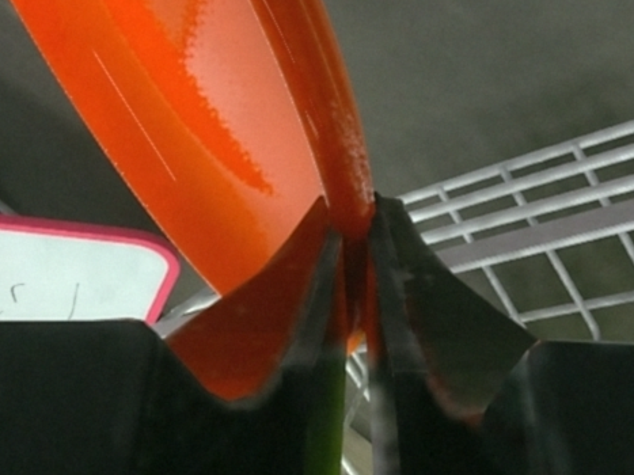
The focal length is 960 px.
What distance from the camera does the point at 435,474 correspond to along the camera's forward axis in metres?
0.074

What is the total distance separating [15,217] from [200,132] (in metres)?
0.240

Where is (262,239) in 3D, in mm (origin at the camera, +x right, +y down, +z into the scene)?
(-11, 0, 203)

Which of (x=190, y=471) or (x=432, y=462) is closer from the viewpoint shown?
(x=190, y=471)

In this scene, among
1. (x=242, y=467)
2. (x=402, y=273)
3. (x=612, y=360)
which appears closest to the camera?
(x=612, y=360)

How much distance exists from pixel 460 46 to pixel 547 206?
10.3 centimetres

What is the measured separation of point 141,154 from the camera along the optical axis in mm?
234

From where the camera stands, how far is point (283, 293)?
102mm

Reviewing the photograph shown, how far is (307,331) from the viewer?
0.305 feet

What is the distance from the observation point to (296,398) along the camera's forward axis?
0.078 meters

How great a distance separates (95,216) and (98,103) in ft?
0.994

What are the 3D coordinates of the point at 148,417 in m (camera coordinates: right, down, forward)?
(-0.006, 0.007, 0.037)

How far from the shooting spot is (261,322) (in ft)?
0.306

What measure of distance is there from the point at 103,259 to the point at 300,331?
1.237ft

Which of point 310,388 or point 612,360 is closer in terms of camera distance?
point 612,360

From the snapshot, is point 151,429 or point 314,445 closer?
point 151,429

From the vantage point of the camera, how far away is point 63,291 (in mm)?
478

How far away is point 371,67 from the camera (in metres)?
0.369

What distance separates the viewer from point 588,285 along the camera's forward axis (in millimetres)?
376

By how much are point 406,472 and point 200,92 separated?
5.19 inches

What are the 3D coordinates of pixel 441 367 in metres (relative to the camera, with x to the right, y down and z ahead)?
(0.010, 0.011, 0.081)

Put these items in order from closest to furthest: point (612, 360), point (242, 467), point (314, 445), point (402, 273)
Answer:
point (612, 360) → point (242, 467) → point (314, 445) → point (402, 273)

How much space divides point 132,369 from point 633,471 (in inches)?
0.72
